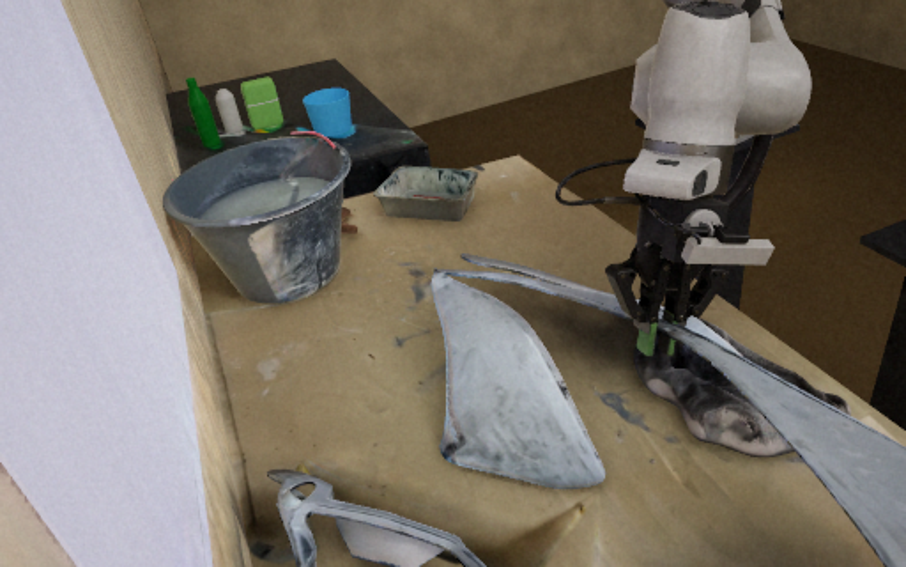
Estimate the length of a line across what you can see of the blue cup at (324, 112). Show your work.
Real span ≈ 11.1 cm
Edges: (307, 114), (350, 111)
Apparent span = √((350 − 307)² + (114 − 111)²) = 43 px
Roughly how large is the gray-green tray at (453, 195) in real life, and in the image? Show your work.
Real span ≈ 19.2 cm
Edges: (375, 189), (474, 196)
Apparent span = √((474 − 375)² + (196 − 189)²) = 99 px
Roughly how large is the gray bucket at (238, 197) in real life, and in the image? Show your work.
Real span ≈ 28.2 cm
Edges: (216, 263), (343, 147)
Apparent span = √((343 − 216)² + (263 − 147)²) = 172 px
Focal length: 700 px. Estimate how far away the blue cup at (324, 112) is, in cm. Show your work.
Distance from the camera = focal length × real span / apparent span = 700 × 11.1 / 43 = 180.7 cm
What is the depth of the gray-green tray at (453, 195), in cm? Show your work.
Distance from the camera = focal length × real span / apparent span = 700 × 19.2 / 99 = 135.8 cm
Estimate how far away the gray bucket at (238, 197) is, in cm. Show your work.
Distance from the camera = focal length × real span / apparent span = 700 × 28.2 / 172 = 114.8 cm
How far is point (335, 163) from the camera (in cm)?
120.3
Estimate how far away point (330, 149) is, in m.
1.21
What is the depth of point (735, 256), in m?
0.64
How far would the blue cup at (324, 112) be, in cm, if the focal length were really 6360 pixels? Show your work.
Distance from the camera = focal length × real span / apparent span = 6360 × 11.1 / 43 = 1641.8 cm
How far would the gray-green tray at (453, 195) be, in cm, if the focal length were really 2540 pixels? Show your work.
Distance from the camera = focal length × real span / apparent span = 2540 × 19.2 / 99 = 492.6 cm
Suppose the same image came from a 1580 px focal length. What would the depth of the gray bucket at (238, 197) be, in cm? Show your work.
Distance from the camera = focal length × real span / apparent span = 1580 × 28.2 / 172 = 259.0 cm
